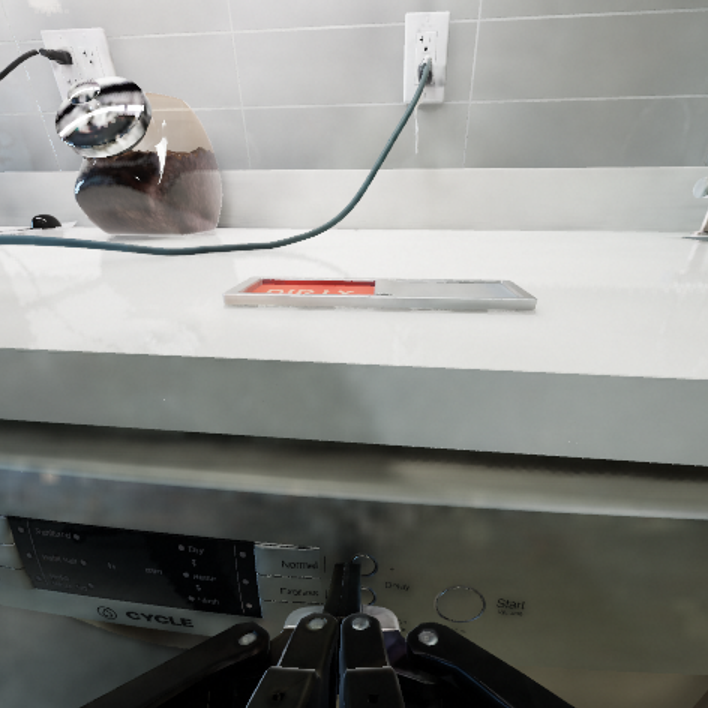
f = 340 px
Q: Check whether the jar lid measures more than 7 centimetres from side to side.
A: yes
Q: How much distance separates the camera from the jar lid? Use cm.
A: Around 44.3 centimetres.
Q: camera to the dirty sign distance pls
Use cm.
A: The camera is 20.5 centimetres from the dirty sign.
